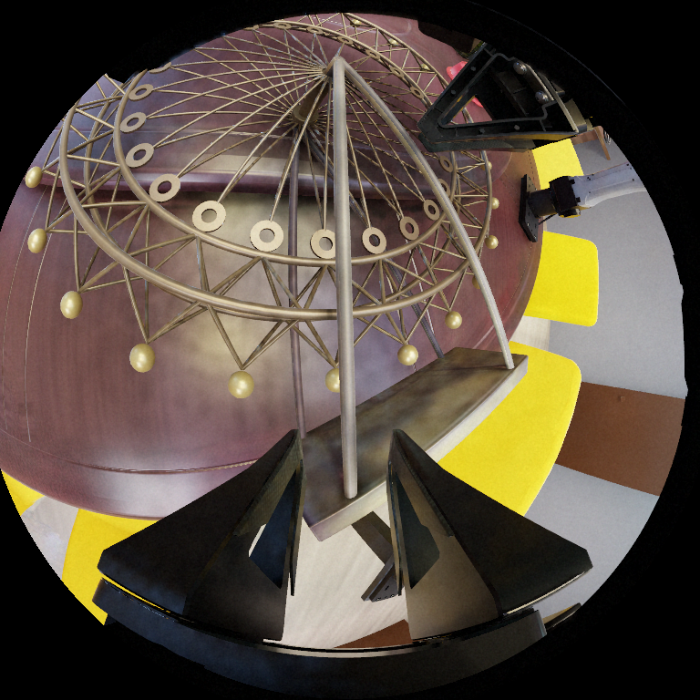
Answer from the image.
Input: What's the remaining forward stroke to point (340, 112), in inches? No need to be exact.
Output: 2
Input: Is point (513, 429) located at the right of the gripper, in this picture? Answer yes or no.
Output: yes
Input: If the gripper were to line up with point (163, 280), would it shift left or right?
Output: left
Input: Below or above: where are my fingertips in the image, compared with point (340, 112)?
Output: below
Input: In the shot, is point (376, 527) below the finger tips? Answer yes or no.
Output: yes
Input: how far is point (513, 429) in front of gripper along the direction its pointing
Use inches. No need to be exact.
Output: 8
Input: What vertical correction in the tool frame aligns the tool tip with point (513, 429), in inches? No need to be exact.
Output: 8 down
